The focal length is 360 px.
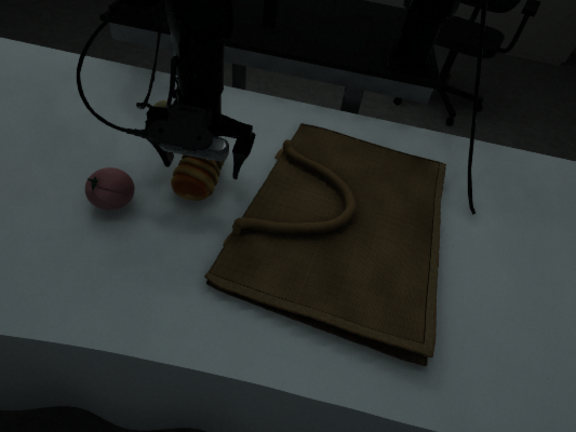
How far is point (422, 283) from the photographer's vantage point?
0.472m

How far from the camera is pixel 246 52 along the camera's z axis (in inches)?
31.02

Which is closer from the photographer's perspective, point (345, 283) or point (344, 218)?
point (345, 283)

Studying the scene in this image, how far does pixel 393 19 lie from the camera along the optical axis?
98.3cm

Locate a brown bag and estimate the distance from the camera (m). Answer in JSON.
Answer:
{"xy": [376, 238], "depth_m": 0.520}

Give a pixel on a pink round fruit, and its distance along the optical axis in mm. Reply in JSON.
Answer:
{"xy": [115, 196], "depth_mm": 498}

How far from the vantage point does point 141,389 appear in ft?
1.433

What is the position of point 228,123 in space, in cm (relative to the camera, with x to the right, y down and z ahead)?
(-8.5, -13.3, 52.5)

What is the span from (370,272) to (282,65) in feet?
1.725

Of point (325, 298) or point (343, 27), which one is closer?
point (325, 298)

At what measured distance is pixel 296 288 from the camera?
45.0 cm

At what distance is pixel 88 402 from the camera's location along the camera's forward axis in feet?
1.720

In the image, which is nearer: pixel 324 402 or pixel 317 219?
pixel 324 402

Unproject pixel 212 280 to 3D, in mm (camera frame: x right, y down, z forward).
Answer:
(-93, 80, 452)

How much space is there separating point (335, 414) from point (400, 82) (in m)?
0.649

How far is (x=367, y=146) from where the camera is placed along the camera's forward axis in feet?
2.212

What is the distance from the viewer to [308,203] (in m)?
0.555

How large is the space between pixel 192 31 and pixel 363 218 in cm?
33.3

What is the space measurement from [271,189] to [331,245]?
13.5 centimetres
